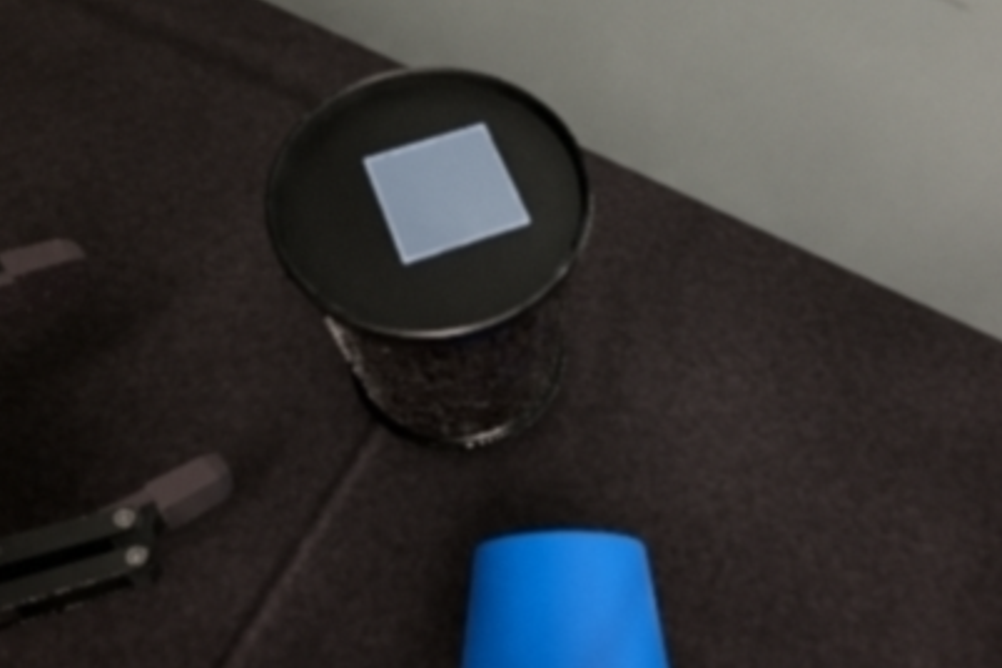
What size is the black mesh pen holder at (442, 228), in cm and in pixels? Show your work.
Actual size ≈ 12.7 cm
Edge pixels: (357, 82), (548, 403)
Size in the image = sqrt((548 - 357)^2 + (403 - 82)^2) = 374 px
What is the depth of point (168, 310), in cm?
25.6
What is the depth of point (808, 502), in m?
0.234
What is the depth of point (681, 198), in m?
0.280
